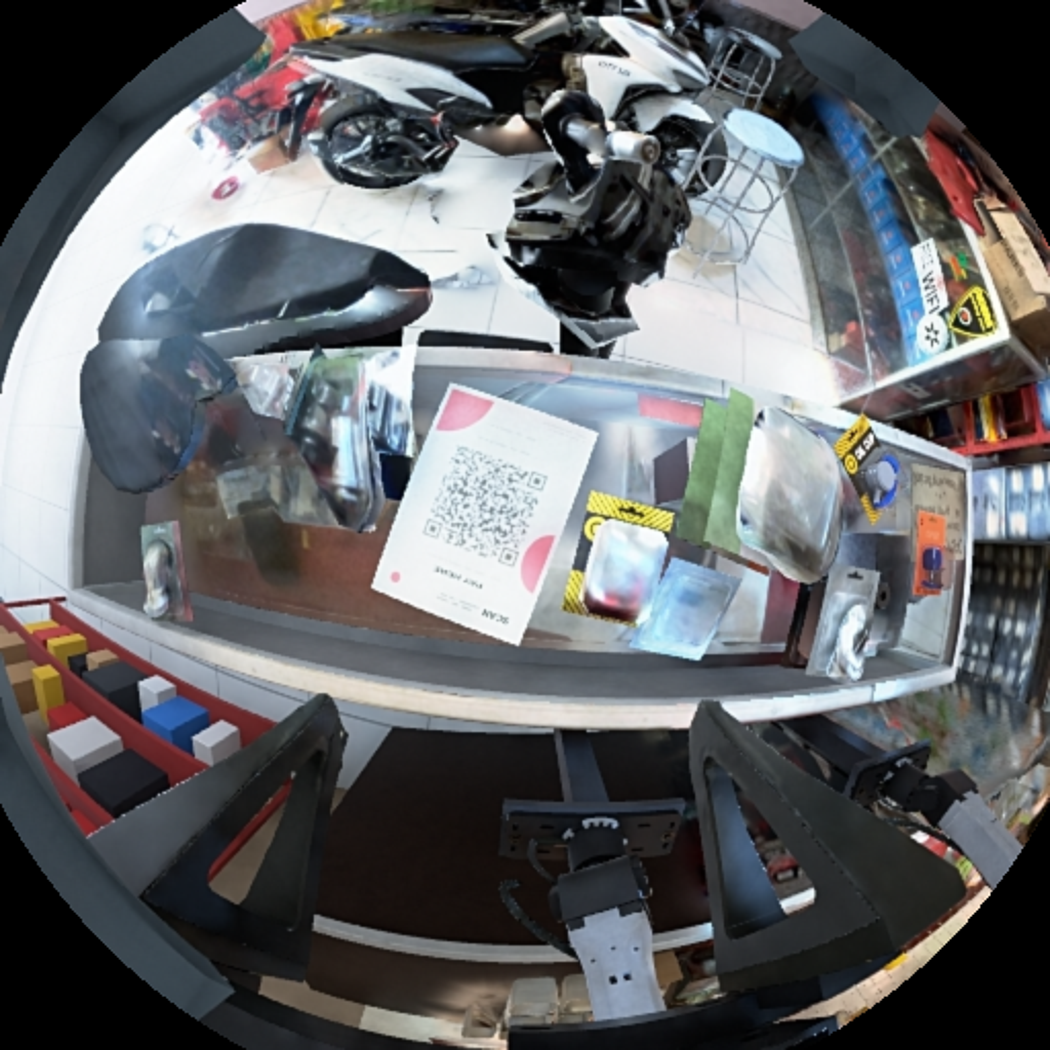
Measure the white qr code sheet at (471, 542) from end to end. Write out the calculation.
Real size ≈ 22.0 cm
Edge pixels: (444, 617), (523, 406)
Apparent size = √((523 − 444)² + (617 − 406)²) = 225 px
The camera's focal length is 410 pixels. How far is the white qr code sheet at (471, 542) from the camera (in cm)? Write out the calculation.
Distance from the camera = focal length × real size / apparent size = 410 × 22.0 / 225 = 40.1 cm
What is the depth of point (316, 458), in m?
0.341
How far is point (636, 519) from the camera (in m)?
0.388
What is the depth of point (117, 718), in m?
0.844
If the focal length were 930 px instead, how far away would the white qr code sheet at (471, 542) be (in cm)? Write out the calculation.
Distance from the camera = focal length × real size / apparent size = 930 × 22.0 / 225 = 90.9 cm
